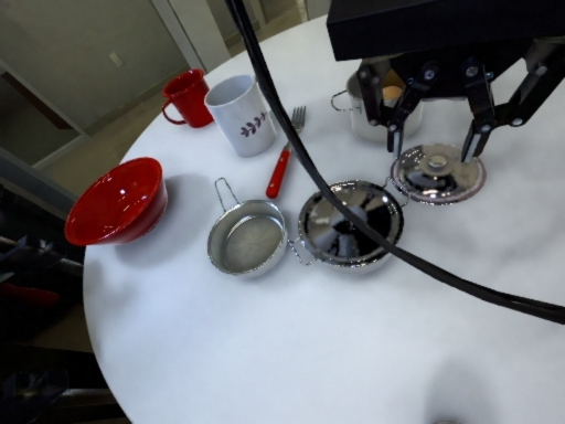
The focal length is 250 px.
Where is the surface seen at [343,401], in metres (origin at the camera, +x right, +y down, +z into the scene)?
(0.048, 0.149, 0.193)

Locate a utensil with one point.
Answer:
(273, 182)

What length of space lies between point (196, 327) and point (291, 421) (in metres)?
0.130

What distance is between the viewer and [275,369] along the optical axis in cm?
22.1

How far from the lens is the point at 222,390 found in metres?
0.225

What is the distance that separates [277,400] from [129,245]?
307mm

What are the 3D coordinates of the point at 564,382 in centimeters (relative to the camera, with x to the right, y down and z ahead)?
(18.8, 11.4, 16.4)

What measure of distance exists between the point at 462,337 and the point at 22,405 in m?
0.371

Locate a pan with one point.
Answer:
(248, 244)

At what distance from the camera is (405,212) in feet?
0.878

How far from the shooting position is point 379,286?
9.19 inches

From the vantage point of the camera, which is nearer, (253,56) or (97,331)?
(253,56)

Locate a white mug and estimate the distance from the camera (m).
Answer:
(240, 117), 0.350 m

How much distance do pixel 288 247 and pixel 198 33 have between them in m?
1.485

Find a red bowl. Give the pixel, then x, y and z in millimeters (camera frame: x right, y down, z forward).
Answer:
[140, 190], at (-250, -38, 432)

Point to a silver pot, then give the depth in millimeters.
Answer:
(354, 269), 230 millimeters

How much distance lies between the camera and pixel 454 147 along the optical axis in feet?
0.933

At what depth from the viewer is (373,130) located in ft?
1.049

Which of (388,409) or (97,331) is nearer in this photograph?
(388,409)

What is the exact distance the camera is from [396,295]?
0.224 metres

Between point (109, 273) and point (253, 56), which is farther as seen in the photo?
point (109, 273)

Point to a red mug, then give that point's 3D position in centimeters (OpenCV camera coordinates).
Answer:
(192,92), at (-17.0, -22.6, 46.3)

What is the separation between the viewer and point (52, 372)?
9.12 inches
